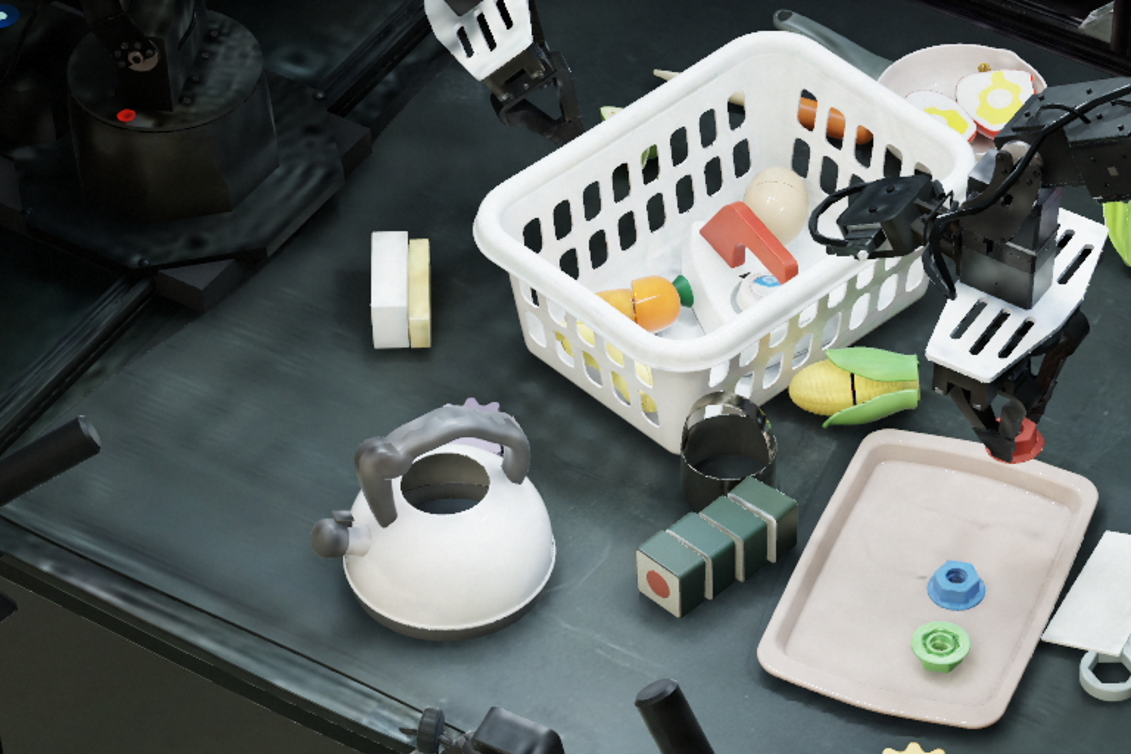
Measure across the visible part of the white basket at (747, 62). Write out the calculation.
Actual size ≈ 28.6 cm
Edges: (533, 354), (926, 112)
Size in the image = sqrt((926 - 533)^2 + (354 - 112)^2) = 462 px
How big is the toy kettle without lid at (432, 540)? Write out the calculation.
Actual size ≈ 13.3 cm
Edges: (401, 425), (460, 640)
Size in the image = sqrt((460 - 401)^2 + (640 - 425)^2) = 223 px
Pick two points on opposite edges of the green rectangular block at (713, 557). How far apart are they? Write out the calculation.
Actual size ≈ 4.9 cm
Edges: (687, 514), (730, 585)
Size in the image = sqrt((730 - 687)^2 + (585 - 514)^2) = 83 px
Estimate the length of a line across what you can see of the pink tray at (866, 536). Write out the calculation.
Actual size ≈ 15.4 cm
Edges: (816, 526), (1045, 627)
Size in the image = sqrt((1045 - 816)^2 + (627 - 526)^2) = 250 px
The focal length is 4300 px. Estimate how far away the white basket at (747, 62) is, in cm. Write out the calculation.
Depth = focal length * actual size / size in the image = 4300 * 28.6 / 462 = 266.2 cm
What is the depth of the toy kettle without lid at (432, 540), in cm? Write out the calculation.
Depth = focal length * actual size / size in the image = 4300 * 13.3 / 223 = 256.5 cm
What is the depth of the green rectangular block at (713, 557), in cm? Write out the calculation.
Depth = focal length * actual size / size in the image = 4300 * 4.9 / 83 = 253.9 cm
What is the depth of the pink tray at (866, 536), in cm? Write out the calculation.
Depth = focal length * actual size / size in the image = 4300 * 15.4 / 250 = 264.9 cm
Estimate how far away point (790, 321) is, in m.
2.593
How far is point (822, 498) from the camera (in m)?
2.591
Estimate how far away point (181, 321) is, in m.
2.703
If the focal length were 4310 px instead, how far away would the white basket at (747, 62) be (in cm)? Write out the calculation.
Depth = focal length * actual size / size in the image = 4310 * 28.6 / 462 = 266.8 cm
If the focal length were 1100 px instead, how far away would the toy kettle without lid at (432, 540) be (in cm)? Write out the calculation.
Depth = focal length * actual size / size in the image = 1100 * 13.3 / 223 = 65.6 cm
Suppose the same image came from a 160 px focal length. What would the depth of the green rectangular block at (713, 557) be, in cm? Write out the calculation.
Depth = focal length * actual size / size in the image = 160 * 4.9 / 83 = 9.4 cm
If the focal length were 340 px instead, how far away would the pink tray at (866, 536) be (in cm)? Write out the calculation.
Depth = focal length * actual size / size in the image = 340 * 15.4 / 250 = 20.9 cm
